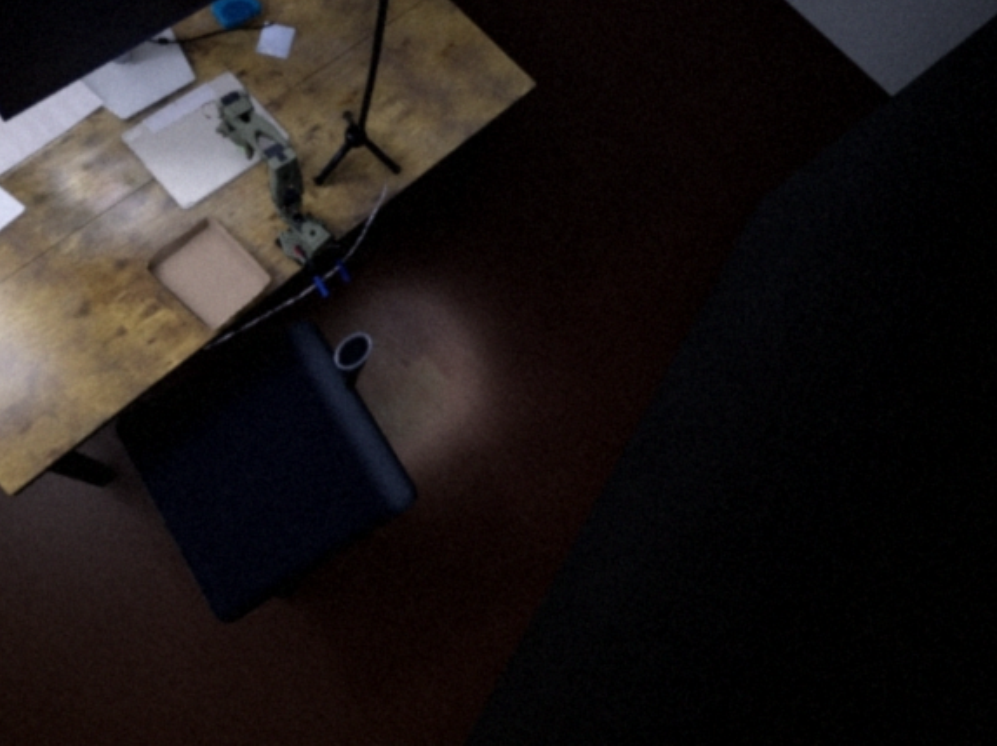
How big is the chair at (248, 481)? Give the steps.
Actual span ≈ 47.5 cm
Opposite edges: (164, 526), (373, 416)
Apparent span = √((373 - 164)² + (526 - 416)²) = 236 px
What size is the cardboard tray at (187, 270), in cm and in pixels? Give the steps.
Actual span ≈ 19.6 cm
Opposite edges: (174, 238), (243, 307)
Apparent span = √((243 - 174)² + (307 - 238)²) = 98 px
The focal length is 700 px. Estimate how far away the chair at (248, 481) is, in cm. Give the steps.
Depth = focal length × actual span / apparent span = 700 × 47.5 / 236 = 140.9 cm
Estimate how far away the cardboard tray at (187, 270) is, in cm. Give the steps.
Depth = focal length × actual span / apparent span = 700 × 19.6 / 98 = 140.0 cm
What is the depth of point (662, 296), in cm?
229.2
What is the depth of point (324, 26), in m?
1.660
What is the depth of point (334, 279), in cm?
211.5
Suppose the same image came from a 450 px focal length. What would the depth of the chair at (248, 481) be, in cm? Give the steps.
Depth = focal length × actual span / apparent span = 450 × 47.5 / 236 = 90.6 cm
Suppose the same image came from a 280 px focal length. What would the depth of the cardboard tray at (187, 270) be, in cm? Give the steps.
Depth = focal length × actual span / apparent span = 280 × 19.6 / 98 = 56.0 cm
